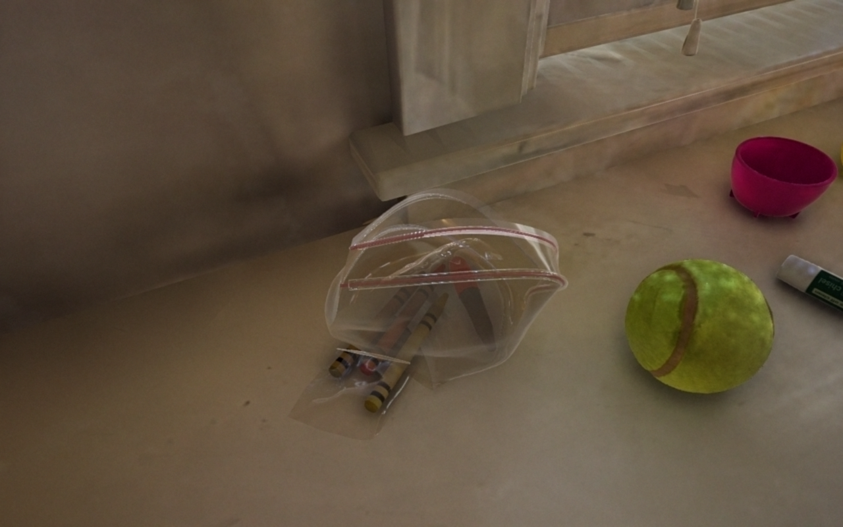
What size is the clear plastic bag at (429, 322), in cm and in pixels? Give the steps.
Physical size ≈ 12.5 cm
Edge pixels: (372, 438), (488, 205)
Apparent size = √((488 - 372)² + (438 - 205)²) = 260 px
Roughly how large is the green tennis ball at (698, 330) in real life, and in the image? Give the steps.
Physical size ≈ 6.0 cm
Edge pixels: (688, 391), (711, 260)
Apparent size = √((711 - 688)² + (391 - 260)²) = 133 px
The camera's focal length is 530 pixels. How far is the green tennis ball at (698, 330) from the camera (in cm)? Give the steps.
Distance = focal length × physical size / apparent size = 530 × 6.0 / 133 = 23.9 cm
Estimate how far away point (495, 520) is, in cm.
22.6
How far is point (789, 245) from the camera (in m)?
0.340
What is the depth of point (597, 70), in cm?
36.8
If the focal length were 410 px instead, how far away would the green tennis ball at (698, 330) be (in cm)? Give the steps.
Distance = focal length × physical size / apparent size = 410 × 6.0 / 133 = 18.5 cm
